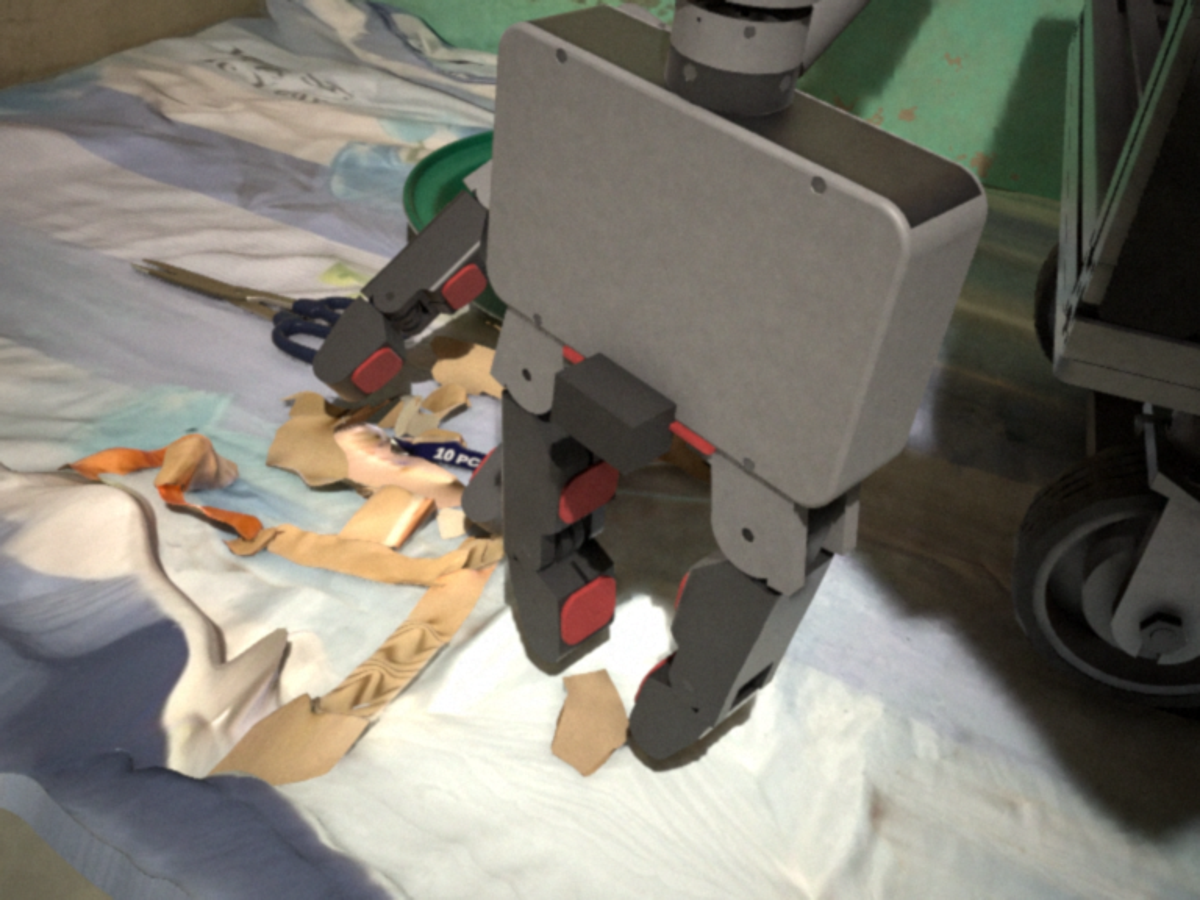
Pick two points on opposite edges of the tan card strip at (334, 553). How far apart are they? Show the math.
Actual span ≈ 13.1 cm
Edge pixels: (231, 539), (455, 570)
Apparent span = √((455 − 231)² + (570 − 539)²) = 226 px
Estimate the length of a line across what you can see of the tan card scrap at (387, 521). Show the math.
Actual span ≈ 3.4 cm
Edge pixels: (368, 499), (404, 541)
Apparent span = √((404 − 368)² + (541 − 499)²) = 55 px
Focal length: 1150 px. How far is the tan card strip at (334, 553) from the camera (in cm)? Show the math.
Depth = focal length × actual span ÷ apparent span = 1150 × 13.1 ÷ 226 = 66.7 cm
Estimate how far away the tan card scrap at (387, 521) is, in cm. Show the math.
Depth = focal length × actual span ÷ apparent span = 1150 × 3.4 ÷ 55 = 71.1 cm
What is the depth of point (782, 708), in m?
0.589
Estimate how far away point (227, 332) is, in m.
0.845
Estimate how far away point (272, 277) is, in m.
0.921
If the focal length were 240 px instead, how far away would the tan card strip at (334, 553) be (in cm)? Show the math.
Depth = focal length × actual span ÷ apparent span = 240 × 13.1 ÷ 226 = 13.9 cm
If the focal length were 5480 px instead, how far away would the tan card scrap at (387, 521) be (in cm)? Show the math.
Depth = focal length × actual span ÷ apparent span = 5480 × 3.4 ÷ 55 = 338.8 cm
